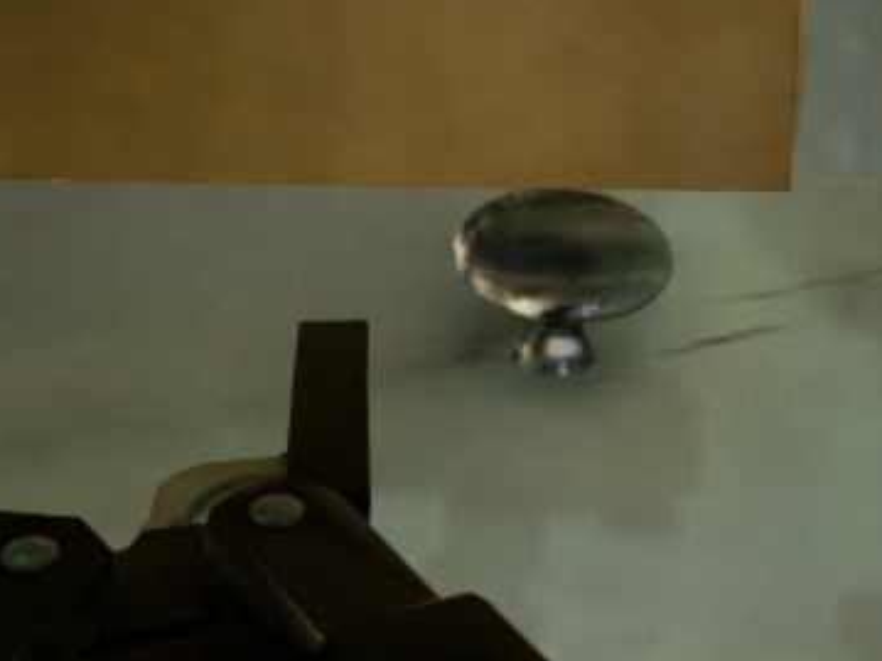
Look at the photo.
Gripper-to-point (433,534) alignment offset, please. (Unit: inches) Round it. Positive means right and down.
(-1, 1)
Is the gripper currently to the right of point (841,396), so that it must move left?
No.
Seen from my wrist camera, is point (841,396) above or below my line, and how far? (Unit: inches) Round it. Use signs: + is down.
1
